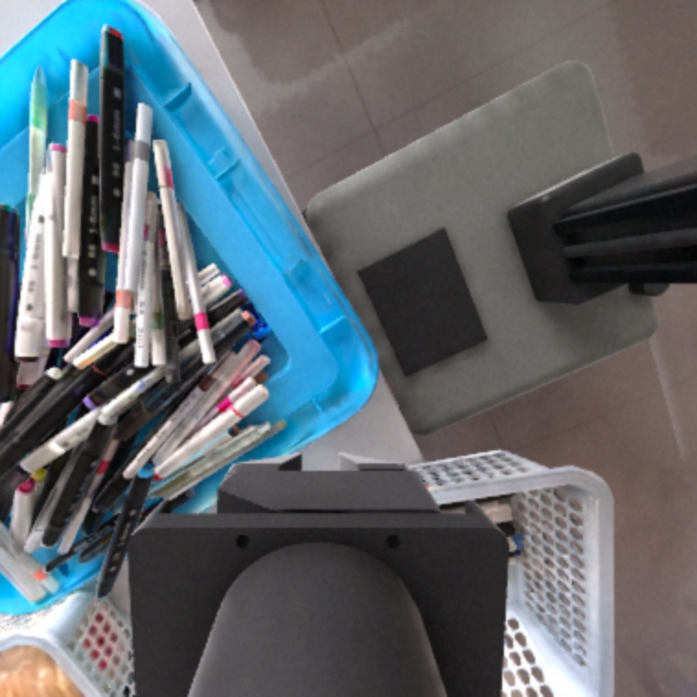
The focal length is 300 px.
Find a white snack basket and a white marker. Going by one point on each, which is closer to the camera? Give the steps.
White snack basket: at (59, 620), depth ≈ 27.8 cm
White marker: at (170, 201), depth ≈ 22.9 cm
Compare the depths: 22.9 < 27.8
Answer: white marker
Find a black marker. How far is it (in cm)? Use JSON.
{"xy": [111, 107], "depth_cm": 21.3}
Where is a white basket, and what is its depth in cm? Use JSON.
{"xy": [600, 532], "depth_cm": 22.6}
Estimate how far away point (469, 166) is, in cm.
45.1
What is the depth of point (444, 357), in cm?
50.3
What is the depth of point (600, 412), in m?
0.731
